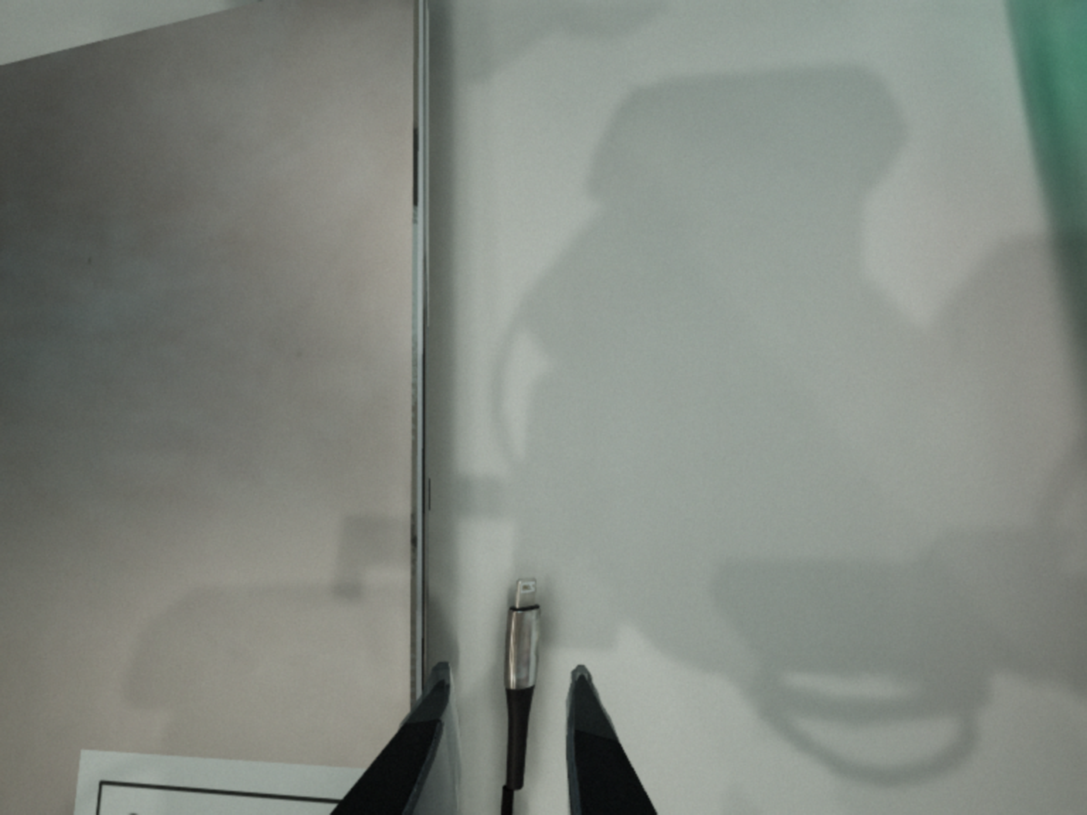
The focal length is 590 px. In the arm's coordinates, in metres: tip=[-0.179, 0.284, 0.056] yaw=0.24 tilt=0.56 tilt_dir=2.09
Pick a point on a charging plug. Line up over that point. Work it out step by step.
Charging plug: at (521, 627)
Where the gripper would land: (570, 637)
Error right in the image ≈ -0.010 m
Error up in the image ≈ 0.004 m
Image right, in the arm's axes = (cos(yaw), sin(yaw)) = (cos(0.24), sin(0.24)) = (0.971, 0.238)
Image up, in the arm's axes = (-sin(yaw), cos(yaw)) = (-0.238, 0.971)
Move = error right * image right + error up * image up = -0.010 * (0.971, 0.238) + 0.004 * (-0.238, 0.971) = (-0.011, 0.002) m
Target = tip + move = (-0.179, 0.284) + (-0.011, 0.002) = (-0.190, 0.286) m
Distance to move = sqrt((-0.011)^2 + 0.002^2) = 0.011 m
Already lined up (within 0.02 m)? 0.011 < 0.02, so yes
